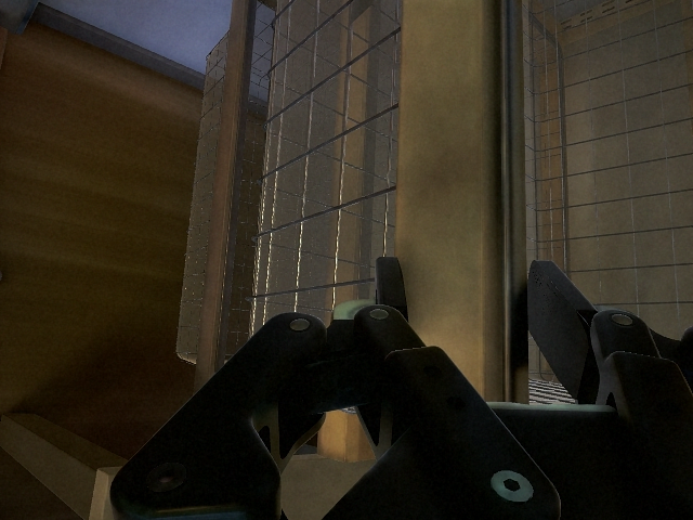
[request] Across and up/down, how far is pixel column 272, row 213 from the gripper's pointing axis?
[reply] 8.0 cm left, 1.3 cm down
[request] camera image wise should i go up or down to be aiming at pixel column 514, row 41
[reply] up
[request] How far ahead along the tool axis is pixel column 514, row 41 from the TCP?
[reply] 2.0 cm
